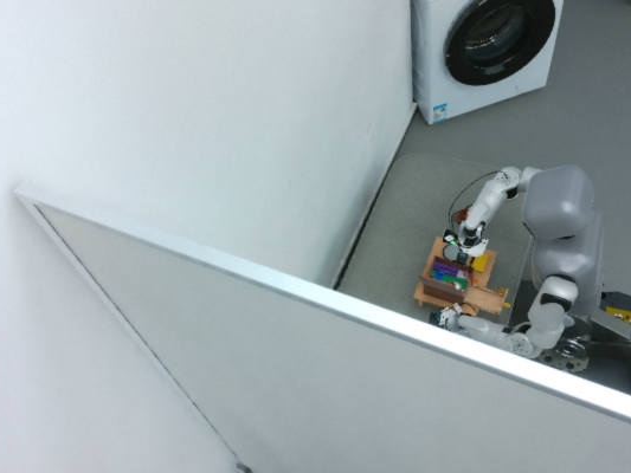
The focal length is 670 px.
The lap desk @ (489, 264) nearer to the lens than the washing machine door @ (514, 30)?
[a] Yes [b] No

[a]

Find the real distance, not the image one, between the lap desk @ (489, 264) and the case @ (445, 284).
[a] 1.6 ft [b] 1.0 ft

[b]

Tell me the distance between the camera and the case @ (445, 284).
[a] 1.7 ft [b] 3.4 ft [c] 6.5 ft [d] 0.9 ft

[c]

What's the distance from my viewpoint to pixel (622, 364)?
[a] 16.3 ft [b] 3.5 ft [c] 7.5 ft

[c]

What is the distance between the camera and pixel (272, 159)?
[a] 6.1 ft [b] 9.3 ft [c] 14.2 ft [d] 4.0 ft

[a]

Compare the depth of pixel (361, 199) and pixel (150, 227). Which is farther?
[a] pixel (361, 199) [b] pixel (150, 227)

[a]

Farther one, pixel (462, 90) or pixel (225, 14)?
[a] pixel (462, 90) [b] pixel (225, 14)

[a]

